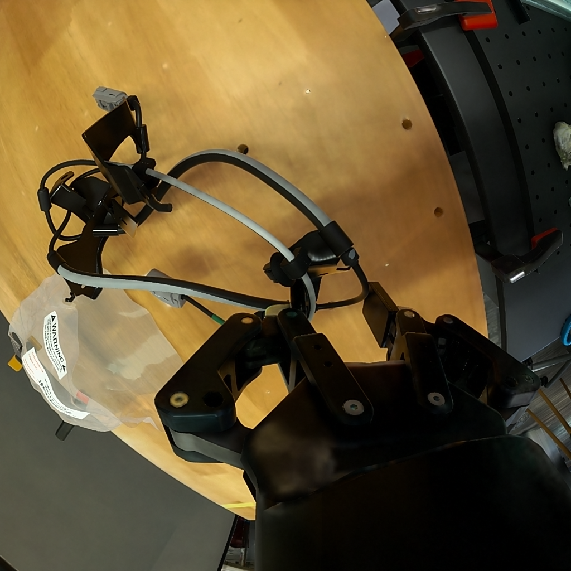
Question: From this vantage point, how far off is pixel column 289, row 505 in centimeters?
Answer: 4.3 centimeters.

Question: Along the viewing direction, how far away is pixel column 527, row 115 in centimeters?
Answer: 16.6 centimeters.

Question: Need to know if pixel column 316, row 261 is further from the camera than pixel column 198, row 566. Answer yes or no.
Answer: No.

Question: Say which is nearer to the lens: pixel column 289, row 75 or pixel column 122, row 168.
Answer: Pixel column 122, row 168.

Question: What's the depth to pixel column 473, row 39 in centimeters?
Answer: 14.5 centimeters.

